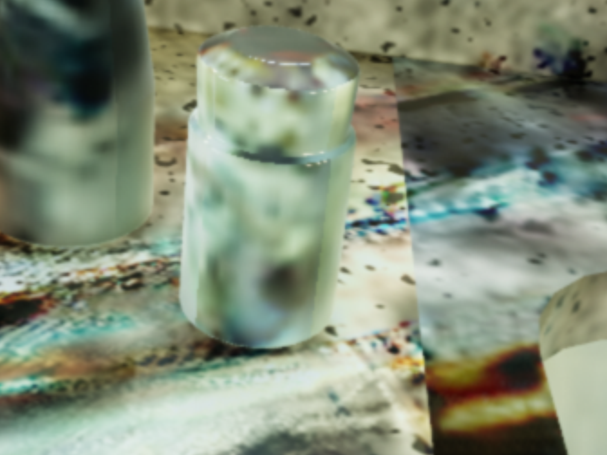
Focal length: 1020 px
**Question:** Please give distance of the pepper mill @ x=46, y=186 from the salt shaker @ x=277, y=152. Answer in centimeters. Digits only.
**Answer:** 8.5

**Question:** Say the depth of the salt shaker @ x=277, y=152. Answer in centimeters. Digits only.
**Answer:** 25.3

**Question:** Which is nearer to us in this shot, the pepper mill @ x=46, y=186 or the spot at x=261, y=47?
**Answer:** spot at x=261, y=47

